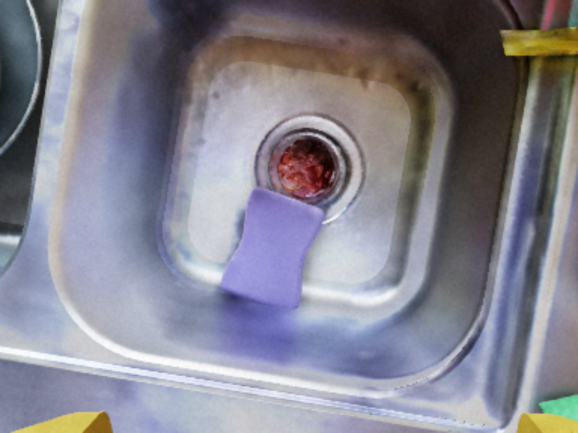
does the purple sponge at 255,268 sit further than 50in away from the lens
(yes/no)
=> No.
Which is farther away in this picture, the spot at pixel 277,116 or the spot at pixel 100,214? Tell me briefly.
=> That would be the spot at pixel 277,116.
Tell me the distance from the camera to the reddish debris at 304,164. Tell me briefly.
=> Around 21.6in.
What's the straight distance from the reddish debris at 304,164 over to the purple sponge at 255,268? Tell me briefly.
=> Approximately 4.4in.
Estimate how far the spot at pixel 256,349 lies from the spot at pixel 405,39 in the physical scene. Tell me briefly.
=> Approximately 11.6in.
Estimate the distance from the camera to the spot at pixel 467,209. Tell me briefly.
=> It's 16.9in away.
So how far away from us is the spot at pixel 249,125 in this picture? Tell me briefly.
=> 21.8in or so.
